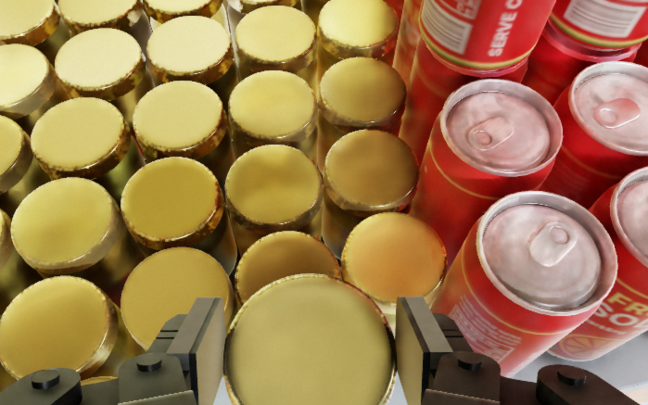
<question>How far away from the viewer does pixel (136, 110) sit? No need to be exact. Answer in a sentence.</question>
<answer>It's about 30 centimeters away.</answer>
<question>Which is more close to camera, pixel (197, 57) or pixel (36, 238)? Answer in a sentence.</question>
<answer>Pixel (36, 238) is closer.</answer>
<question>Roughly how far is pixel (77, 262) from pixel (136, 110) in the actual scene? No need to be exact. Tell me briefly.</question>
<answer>Around 9 centimeters, point to point.</answer>
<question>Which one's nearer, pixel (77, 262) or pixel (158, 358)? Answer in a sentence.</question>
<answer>Pretty sure it's pixel (158, 358).</answer>
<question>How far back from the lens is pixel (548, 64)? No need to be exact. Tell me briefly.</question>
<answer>Roughly 28 centimeters.</answer>
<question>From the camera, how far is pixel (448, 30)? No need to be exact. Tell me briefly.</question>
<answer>Estimated at 24 centimeters.</answer>
